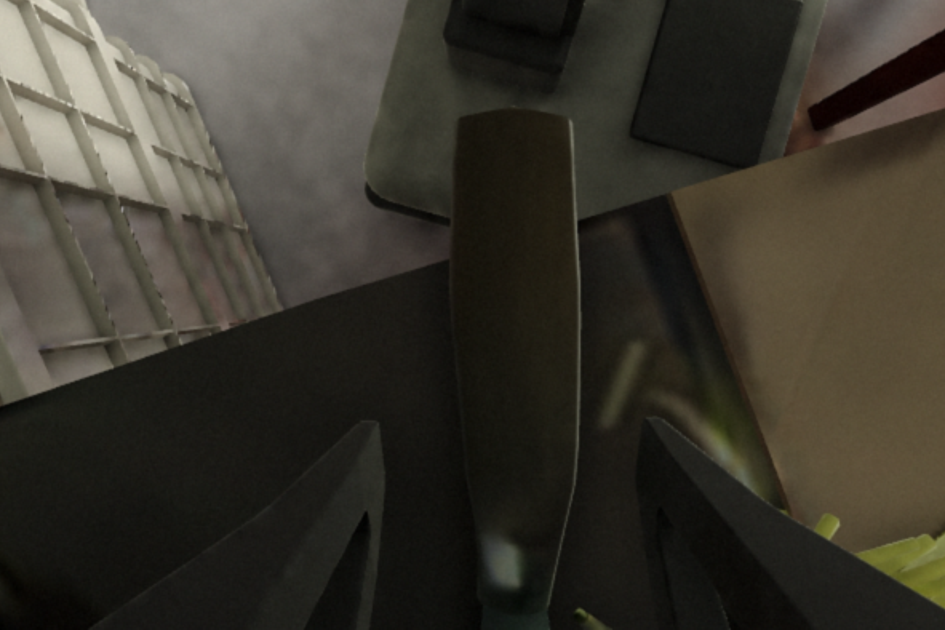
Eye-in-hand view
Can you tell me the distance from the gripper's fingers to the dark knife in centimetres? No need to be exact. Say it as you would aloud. two centimetres
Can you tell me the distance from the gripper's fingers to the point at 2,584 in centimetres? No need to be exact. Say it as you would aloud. twelve centimetres
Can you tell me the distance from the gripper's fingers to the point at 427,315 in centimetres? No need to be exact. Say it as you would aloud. four centimetres
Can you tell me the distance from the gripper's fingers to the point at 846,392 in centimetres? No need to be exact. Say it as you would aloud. seven centimetres
